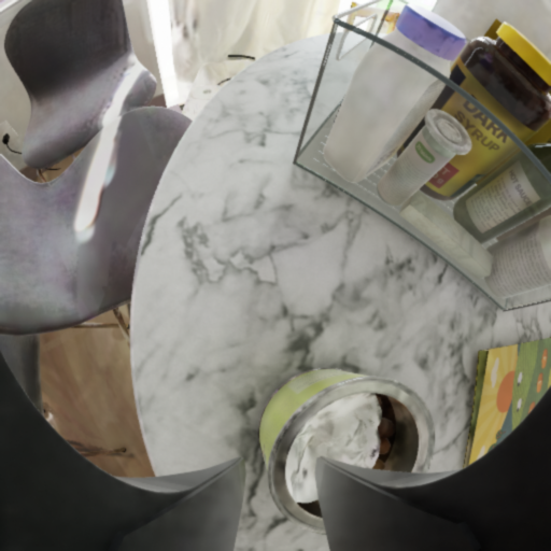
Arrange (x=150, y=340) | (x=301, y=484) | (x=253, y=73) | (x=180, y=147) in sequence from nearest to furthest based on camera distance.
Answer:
(x=301, y=484), (x=150, y=340), (x=180, y=147), (x=253, y=73)

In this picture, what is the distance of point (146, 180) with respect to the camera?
514mm

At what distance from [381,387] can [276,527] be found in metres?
0.14

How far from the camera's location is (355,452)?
12.5cm

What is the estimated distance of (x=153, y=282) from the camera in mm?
167

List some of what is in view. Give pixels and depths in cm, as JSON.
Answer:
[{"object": "clear organizer tray", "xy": [470, 158], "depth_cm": 11.1}]

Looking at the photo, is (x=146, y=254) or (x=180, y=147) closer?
(x=146, y=254)

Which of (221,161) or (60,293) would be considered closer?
(221,161)

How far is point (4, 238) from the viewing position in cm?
29.8

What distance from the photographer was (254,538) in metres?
0.13

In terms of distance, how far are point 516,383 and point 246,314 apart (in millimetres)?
255

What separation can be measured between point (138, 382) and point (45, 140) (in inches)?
29.90

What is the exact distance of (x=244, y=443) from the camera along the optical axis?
0.487 feet

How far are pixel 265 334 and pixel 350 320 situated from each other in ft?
0.19

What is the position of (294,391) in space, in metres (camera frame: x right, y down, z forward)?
(0.010, 0.060, 0.132)

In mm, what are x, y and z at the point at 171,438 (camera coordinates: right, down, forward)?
(-66, 104, 143)

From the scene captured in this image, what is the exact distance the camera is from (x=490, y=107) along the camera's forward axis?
108mm

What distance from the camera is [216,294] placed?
0.562 ft
